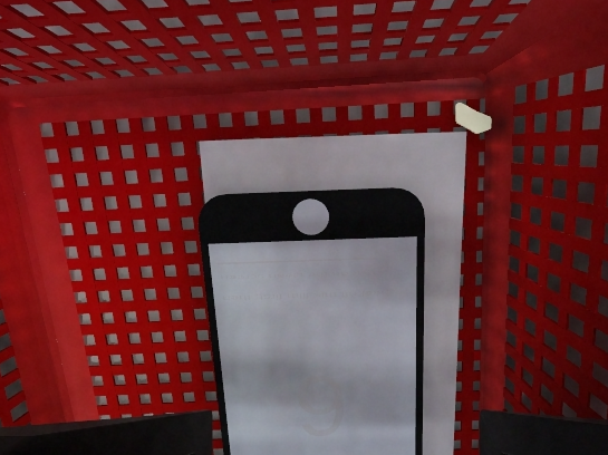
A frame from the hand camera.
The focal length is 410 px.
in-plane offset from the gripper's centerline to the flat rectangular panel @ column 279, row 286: 0.021 meters to the left and 0.043 meters up
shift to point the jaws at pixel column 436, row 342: 0.031 meters to the right and 0.023 meters up
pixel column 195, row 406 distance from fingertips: 0.061 meters
